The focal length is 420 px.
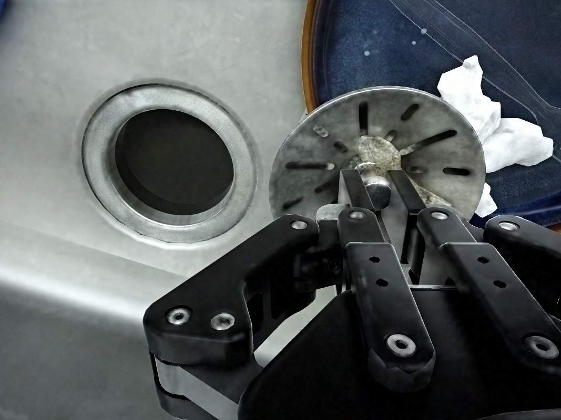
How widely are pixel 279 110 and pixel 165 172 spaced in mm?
111

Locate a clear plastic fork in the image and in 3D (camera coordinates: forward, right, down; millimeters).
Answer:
(505, 75), at (206, 110, -66)

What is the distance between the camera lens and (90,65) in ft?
0.793

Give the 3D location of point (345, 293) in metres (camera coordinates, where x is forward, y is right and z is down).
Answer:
(0.101, 0.016, 0.020)

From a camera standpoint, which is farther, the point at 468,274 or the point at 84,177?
the point at 84,177

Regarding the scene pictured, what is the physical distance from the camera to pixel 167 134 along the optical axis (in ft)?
0.980

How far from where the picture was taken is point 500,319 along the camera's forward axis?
81 millimetres

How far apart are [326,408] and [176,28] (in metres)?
0.217

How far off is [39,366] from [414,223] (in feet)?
0.840

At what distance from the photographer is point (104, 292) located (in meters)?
0.311

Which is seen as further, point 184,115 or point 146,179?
point 146,179

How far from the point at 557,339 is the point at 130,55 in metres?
0.239

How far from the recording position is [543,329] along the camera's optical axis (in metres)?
0.079

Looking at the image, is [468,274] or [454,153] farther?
[454,153]

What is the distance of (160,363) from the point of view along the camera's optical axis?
89 millimetres

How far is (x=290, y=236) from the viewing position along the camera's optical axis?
0.118 metres

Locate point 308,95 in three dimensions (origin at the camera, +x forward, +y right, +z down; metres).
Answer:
(0.212, 0.014, -0.058)

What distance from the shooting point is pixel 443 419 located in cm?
7.0
